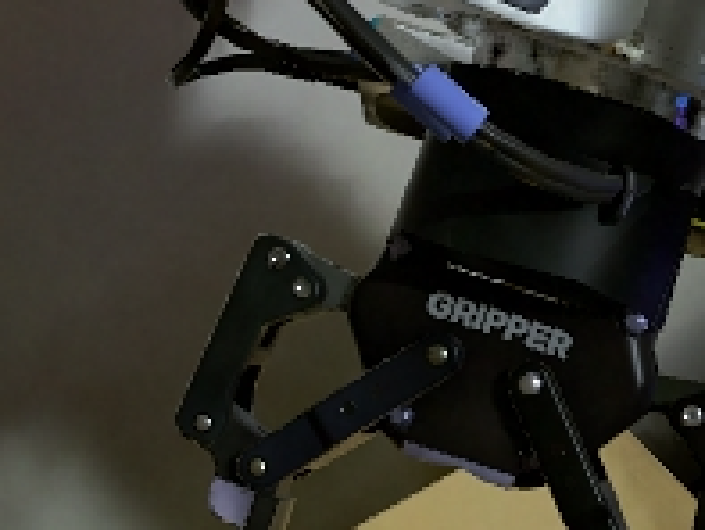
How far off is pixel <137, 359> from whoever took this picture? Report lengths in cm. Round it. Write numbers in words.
one hundred twenty-seven centimetres

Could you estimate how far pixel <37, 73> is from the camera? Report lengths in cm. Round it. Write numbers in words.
one hundred nine centimetres

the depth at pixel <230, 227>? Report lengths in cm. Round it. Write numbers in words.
one hundred twenty-five centimetres

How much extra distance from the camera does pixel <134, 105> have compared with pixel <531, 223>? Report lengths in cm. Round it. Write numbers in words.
fifty-two centimetres

